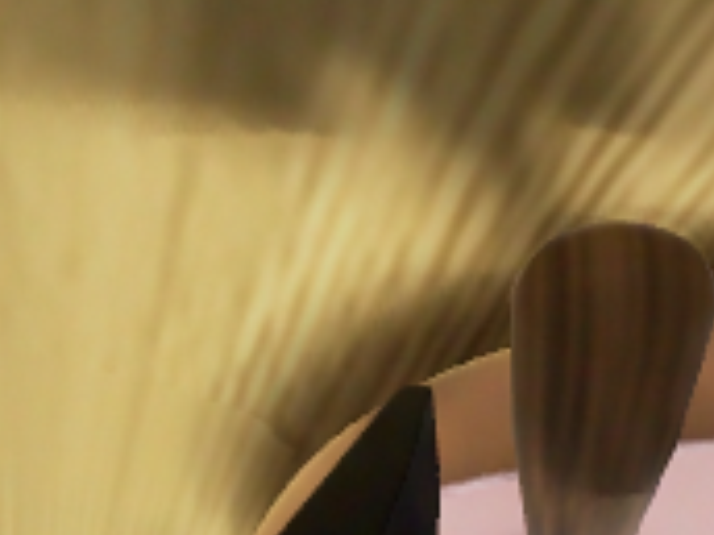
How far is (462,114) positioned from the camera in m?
0.114

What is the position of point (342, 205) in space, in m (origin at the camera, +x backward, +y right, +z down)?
(-0.129, -0.001, -0.008)

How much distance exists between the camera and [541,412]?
7.5 centimetres

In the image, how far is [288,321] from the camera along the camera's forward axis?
0.496 feet

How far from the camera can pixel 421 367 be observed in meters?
0.157

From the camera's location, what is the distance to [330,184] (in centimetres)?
12.7

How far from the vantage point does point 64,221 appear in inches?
5.47

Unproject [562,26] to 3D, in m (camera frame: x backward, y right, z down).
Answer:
(-0.103, 0.023, -0.026)

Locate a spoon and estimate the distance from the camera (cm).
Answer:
[616, 367], 6.3 cm

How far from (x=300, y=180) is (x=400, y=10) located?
0.030 m

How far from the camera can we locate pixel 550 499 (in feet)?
0.302

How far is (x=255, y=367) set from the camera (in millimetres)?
162
